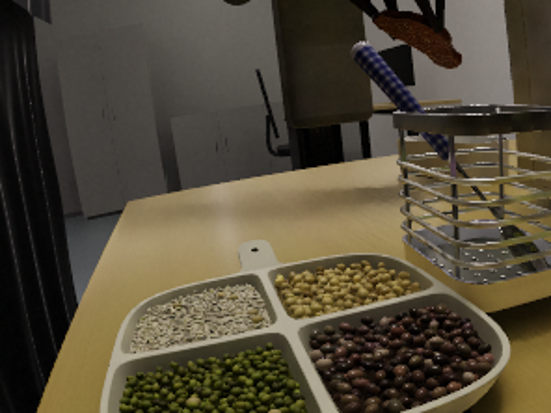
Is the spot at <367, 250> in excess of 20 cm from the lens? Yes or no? Yes
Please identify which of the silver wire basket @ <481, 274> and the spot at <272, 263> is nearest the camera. silver wire basket @ <481, 274>
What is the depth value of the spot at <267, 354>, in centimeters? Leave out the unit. 18.9
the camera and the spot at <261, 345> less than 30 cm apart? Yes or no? Yes
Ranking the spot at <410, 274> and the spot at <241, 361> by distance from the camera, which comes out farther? spot at <410, 274>
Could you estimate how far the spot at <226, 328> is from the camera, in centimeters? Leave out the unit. 22.0
